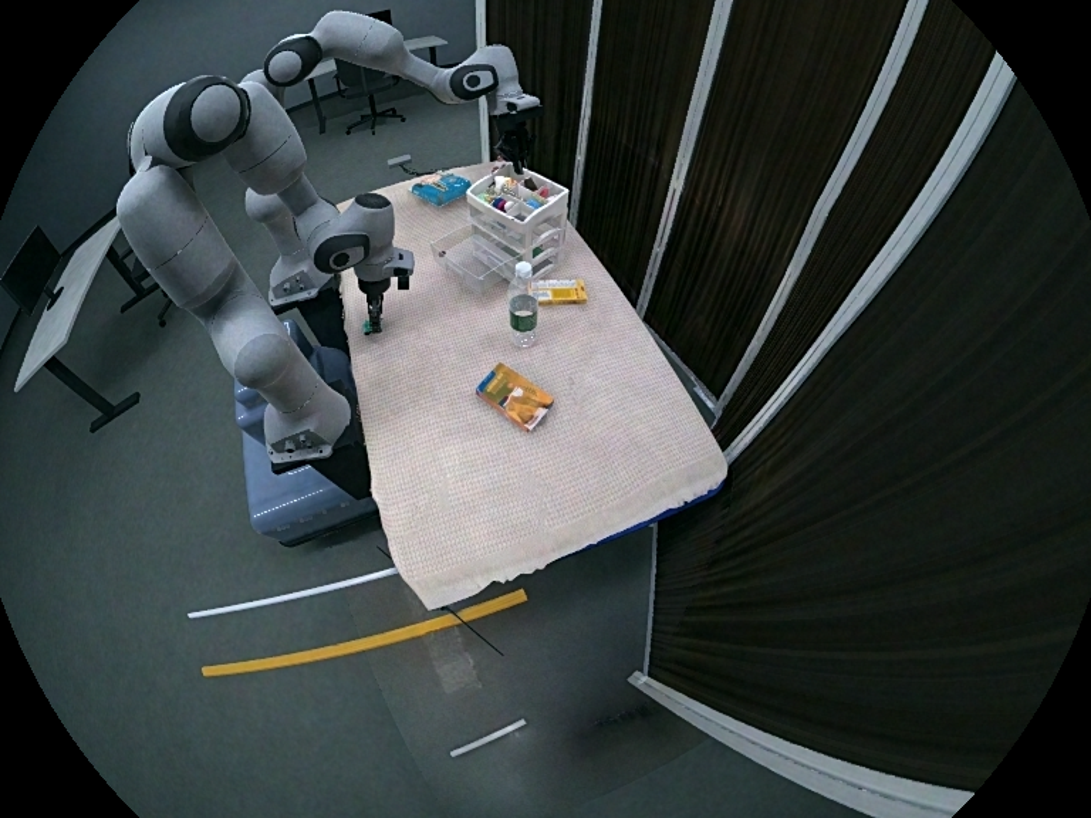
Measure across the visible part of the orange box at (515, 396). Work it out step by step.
True size ≈ 14.9 cm
Endpoints: (487, 375), (542, 417)
Size in pixels = sqrt((542 - 487)^2 + (417 - 375)^2) = 69 px
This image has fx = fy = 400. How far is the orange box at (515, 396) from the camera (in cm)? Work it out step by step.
Depth = focal length * true size / size in pixels = 400 * 14.9 / 69 = 86.4 cm
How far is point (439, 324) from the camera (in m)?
0.93
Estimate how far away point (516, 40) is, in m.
1.02
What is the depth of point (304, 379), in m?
0.62
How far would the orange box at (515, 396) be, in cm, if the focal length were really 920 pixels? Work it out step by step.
Depth = focal length * true size / size in pixels = 920 * 14.9 / 69 = 198.7 cm
